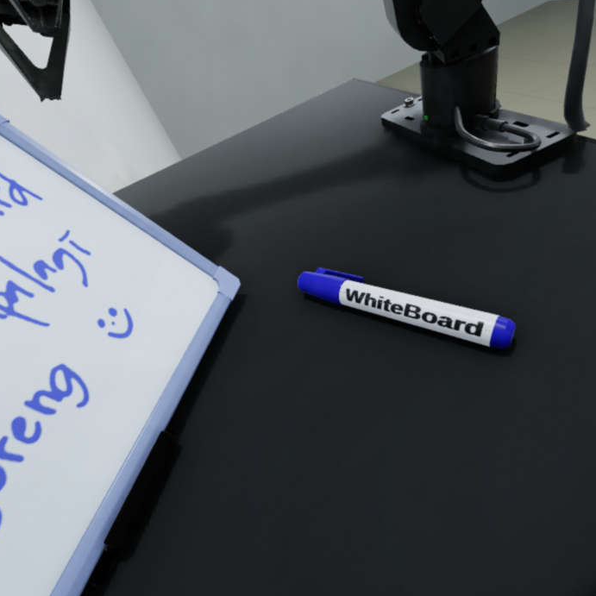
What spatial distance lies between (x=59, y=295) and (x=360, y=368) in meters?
0.174

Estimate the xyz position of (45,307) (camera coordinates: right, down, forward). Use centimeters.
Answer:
(-13.7, 0.5, 18.6)

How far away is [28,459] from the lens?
0.517ft

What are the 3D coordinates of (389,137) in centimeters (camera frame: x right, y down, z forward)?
(10.4, -18.4, 39.6)

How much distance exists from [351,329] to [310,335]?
0.027 metres

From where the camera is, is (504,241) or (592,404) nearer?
(592,404)

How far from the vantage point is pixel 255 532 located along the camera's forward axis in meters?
0.157

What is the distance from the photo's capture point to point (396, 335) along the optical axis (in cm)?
20.5

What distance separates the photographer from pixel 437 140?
32.3cm

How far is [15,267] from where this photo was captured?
185 millimetres

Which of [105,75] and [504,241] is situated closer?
[504,241]

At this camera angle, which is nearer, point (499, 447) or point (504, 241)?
point (499, 447)

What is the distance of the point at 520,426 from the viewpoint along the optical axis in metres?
0.152

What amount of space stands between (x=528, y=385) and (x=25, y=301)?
0.255 metres

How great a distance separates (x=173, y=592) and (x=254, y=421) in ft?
0.260

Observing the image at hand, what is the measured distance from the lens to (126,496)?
0.172 metres

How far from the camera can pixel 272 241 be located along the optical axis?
1.057 feet
